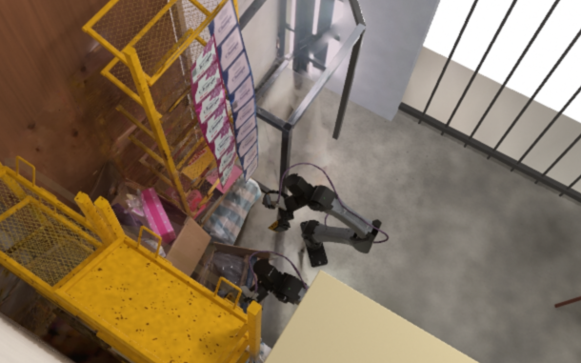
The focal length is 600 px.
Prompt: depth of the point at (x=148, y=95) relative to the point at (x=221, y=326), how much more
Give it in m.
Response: 0.23 m

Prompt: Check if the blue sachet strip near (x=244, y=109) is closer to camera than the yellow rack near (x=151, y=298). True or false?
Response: False

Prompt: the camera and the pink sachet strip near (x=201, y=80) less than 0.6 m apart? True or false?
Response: False

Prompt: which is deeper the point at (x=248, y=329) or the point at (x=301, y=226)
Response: The point at (x=301, y=226)

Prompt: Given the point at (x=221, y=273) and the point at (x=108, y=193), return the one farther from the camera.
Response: The point at (x=221, y=273)

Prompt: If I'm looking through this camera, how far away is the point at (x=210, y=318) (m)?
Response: 1.09 m

